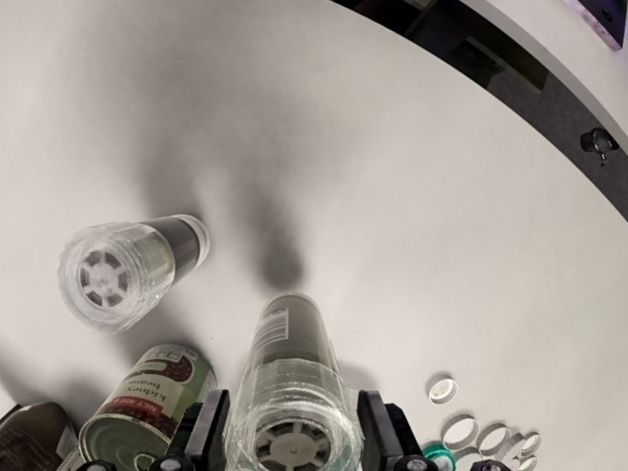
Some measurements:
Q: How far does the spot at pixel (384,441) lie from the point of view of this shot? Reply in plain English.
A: Roughly 8 centimeters.
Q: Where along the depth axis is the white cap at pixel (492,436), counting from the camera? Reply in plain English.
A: The camera is 30 centimeters from the white cap at pixel (492,436).
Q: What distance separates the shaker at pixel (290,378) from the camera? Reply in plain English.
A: Somewhere near 11 centimeters.
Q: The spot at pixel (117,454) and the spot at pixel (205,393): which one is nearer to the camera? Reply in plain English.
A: Going with the spot at pixel (117,454).
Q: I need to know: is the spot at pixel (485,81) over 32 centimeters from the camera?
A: yes
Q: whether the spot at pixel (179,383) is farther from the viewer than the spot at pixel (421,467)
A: yes
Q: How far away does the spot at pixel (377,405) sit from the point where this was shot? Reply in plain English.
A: It's 10 centimeters away.
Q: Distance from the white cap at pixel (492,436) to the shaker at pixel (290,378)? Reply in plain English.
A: Around 33 centimeters.
